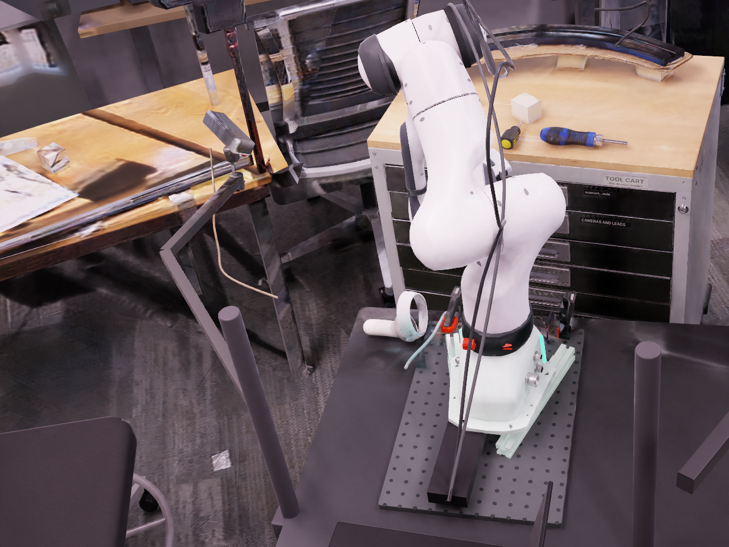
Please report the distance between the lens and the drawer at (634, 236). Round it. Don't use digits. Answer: two hundred twenty-seven centimetres
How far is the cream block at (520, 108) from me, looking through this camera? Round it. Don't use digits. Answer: two hundred thirty-one centimetres
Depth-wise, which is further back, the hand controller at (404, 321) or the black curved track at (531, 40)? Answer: the black curved track
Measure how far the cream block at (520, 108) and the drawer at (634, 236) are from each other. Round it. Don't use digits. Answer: thirty-seven centimetres
